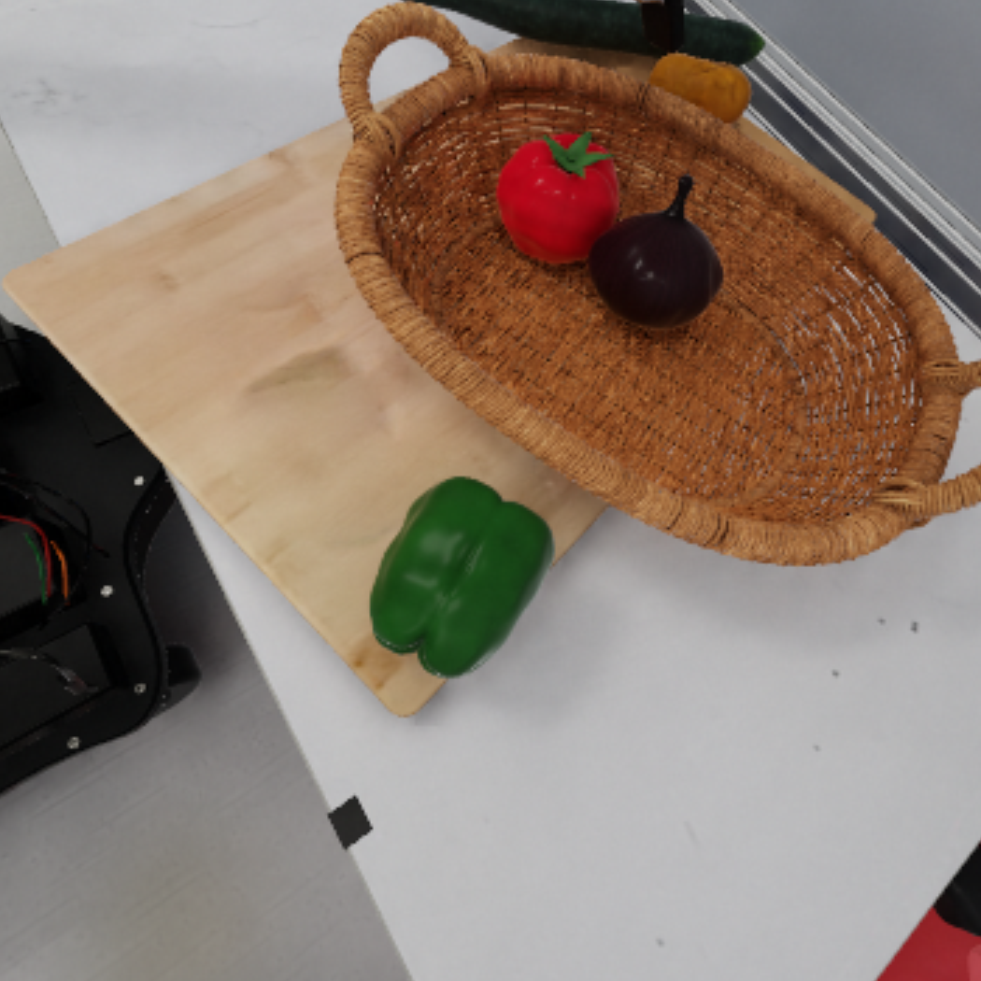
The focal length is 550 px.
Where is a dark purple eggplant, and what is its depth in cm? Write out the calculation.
Location: (688, 270)
Edges: (629, 215), (700, 316)
Size in pixels = sqrt((700 - 629)^2 + (316 - 215)^2) = 123 px
True size ≈ 7.7 cm
Distance = focal length * true size / size in pixels = 550 * 7.7 / 123 = 34.4 cm
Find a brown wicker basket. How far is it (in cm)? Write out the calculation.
Location: (413, 309)
Edges: (342, 102), (968, 509)
Size in pixels = sqrt((968 - 342)^2 + (509 - 102)^2) = 747 px
True size ≈ 37.8 cm
Distance = focal length * true size / size in pixels = 550 * 37.8 / 747 = 27.8 cm
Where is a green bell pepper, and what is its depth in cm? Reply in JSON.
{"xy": [438, 601], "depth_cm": 23.0}
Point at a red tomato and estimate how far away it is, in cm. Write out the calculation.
Location: (536, 186)
Edges: (499, 202), (619, 194)
Size in pixels = sqrt((619 - 499)^2 + (202 - 194)^2) = 120 px
True size ≈ 7.9 cm
Distance = focal length * true size / size in pixels = 550 * 7.9 / 120 = 36.2 cm
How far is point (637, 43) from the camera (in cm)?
51.5
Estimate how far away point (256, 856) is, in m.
0.655
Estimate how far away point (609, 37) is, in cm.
50.9
